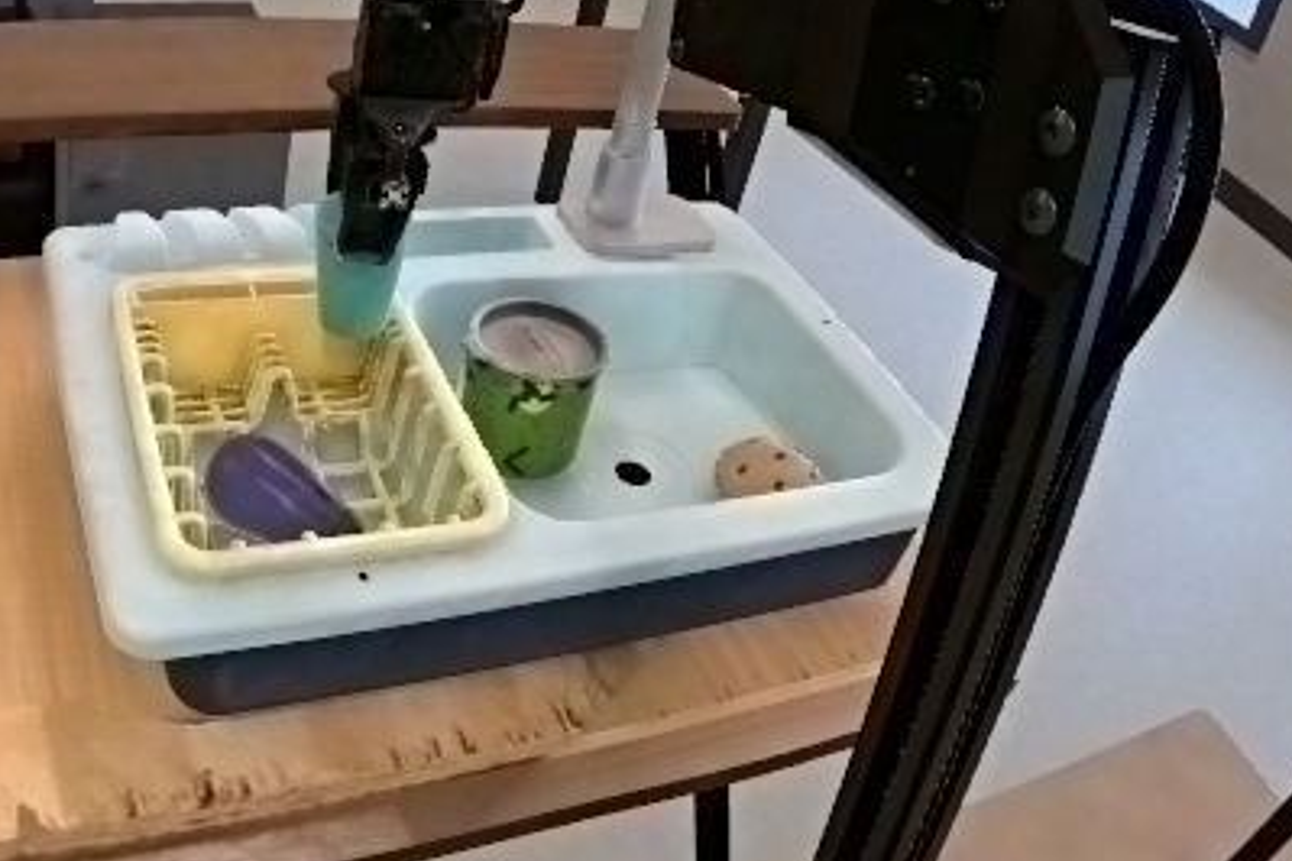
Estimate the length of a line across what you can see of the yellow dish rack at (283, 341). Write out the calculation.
Actual size ≈ 13.2 cm
Edge pixels: (130, 433), (449, 393)
Size in the image = √((449 - 130)² + (433 - 393)²) = 321 px
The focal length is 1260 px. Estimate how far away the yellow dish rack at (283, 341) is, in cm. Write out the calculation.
Distance = focal length × actual size / size in the image = 1260 × 13.2 / 321 = 51.8 cm
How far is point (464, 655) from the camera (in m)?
0.494
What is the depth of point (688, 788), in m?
0.515
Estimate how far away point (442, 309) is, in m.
0.607
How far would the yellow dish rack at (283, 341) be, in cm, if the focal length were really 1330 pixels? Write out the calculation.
Distance = focal length × actual size / size in the image = 1330 × 13.2 / 321 = 54.7 cm
